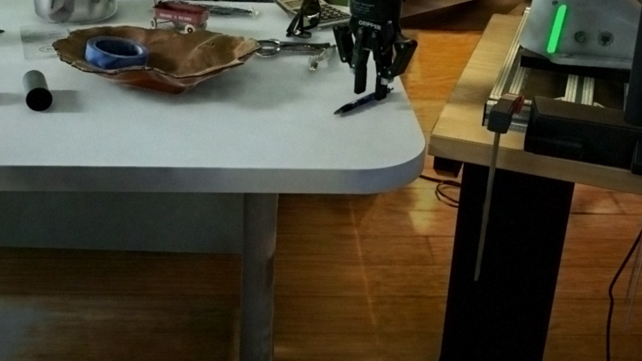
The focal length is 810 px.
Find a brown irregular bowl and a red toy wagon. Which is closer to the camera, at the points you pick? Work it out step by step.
Brown irregular bowl: pixel (200, 56), depth ~ 128.5 cm
Red toy wagon: pixel (173, 7), depth ~ 148.8 cm
Depths: 128.5 < 148.8
Closer: brown irregular bowl
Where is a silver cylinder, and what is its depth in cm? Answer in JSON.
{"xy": [32, 78], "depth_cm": 115.9}
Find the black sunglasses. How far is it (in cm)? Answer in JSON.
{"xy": [309, 10], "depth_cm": 154.5}
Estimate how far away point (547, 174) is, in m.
1.059
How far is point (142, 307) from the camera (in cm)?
191.1
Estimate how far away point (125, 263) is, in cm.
207.6
